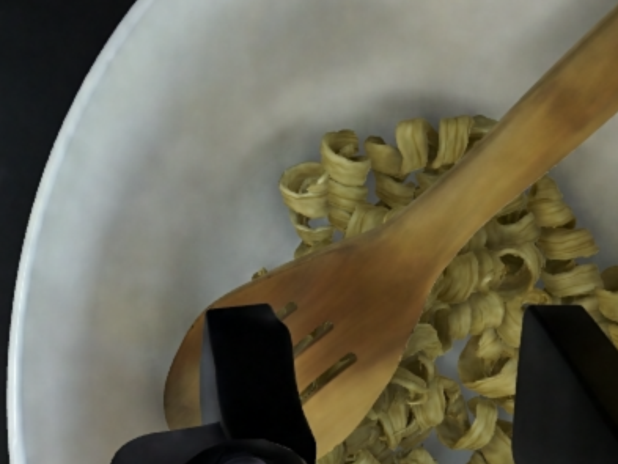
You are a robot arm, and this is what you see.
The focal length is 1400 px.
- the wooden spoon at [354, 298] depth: 16.8 inches.
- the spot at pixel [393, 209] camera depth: 18.7 inches.
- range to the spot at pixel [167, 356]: 18.3 inches.
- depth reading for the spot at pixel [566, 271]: 19.9 inches.
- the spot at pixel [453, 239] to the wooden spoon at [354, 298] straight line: 1.5 inches.
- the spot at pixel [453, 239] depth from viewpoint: 16.1 inches.
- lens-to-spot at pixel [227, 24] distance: 15.1 inches.
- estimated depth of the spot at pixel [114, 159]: 14.5 inches.
